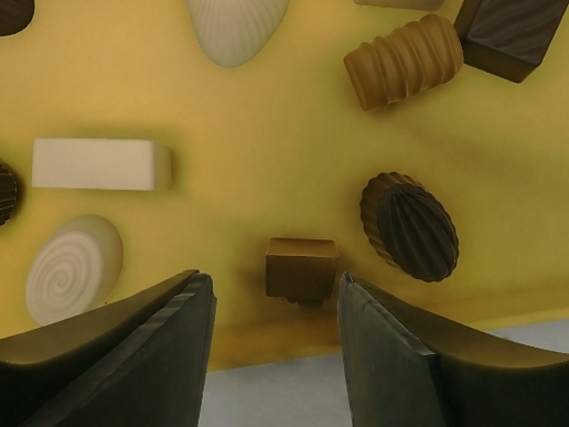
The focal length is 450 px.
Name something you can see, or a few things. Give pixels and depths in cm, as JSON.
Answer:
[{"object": "brown chocolate", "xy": [312, 278], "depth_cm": 12.9}, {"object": "white oval chocolate", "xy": [82, 285], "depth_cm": 14.1}, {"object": "dark oval chocolate", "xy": [385, 201], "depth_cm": 13.3}, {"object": "white pointed chocolate", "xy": [231, 10], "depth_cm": 12.9}]

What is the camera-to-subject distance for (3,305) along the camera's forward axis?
15.6 centimetres

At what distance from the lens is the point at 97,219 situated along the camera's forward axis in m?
0.148

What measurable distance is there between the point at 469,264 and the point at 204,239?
3.49 inches

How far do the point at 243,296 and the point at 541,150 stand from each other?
0.109 m

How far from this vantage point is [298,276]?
0.129m

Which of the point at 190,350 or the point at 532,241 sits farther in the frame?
the point at 532,241

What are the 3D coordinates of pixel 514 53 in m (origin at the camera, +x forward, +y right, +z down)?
(0.128, 0.065, -0.045)

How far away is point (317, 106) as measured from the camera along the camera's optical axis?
0.145 meters

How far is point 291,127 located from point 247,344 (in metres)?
0.072

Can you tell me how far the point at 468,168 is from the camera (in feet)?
0.483

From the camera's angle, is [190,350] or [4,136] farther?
[4,136]

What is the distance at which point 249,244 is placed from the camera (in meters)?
0.152

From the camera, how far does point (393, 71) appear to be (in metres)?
0.126

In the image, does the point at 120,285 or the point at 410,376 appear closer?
the point at 410,376

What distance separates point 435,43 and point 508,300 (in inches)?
3.31

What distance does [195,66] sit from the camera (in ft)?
0.469

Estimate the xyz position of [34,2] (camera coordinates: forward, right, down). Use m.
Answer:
(0.140, -0.078, -0.066)
